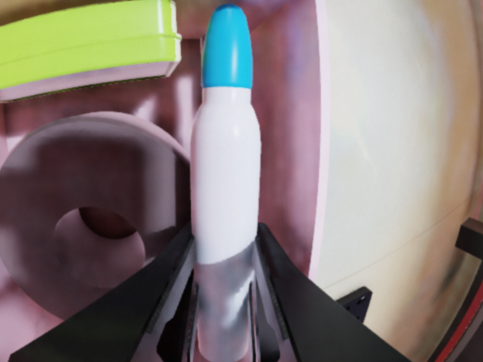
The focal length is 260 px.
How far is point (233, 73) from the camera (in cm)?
7.3
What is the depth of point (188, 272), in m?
0.070
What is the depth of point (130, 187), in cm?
9.0
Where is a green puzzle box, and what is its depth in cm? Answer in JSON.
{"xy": [10, 56], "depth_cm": 5.3}
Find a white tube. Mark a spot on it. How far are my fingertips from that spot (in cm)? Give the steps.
Where the fingertips would meet: at (224, 235), depth ≈ 9.8 cm
White tube: at (225, 211), depth ≈ 7.5 cm
Ahead = object depth - fingertip depth = 7.5 - 9.8 = -2.3 cm
Right of the fingertips ≈ 0.1 cm
Down from the fingertips ≈ -1.6 cm
Total distance = √(ahead² + right² + down²) = √((-2.3)² + 0.1² + (-1.6)²) = 2.8 cm
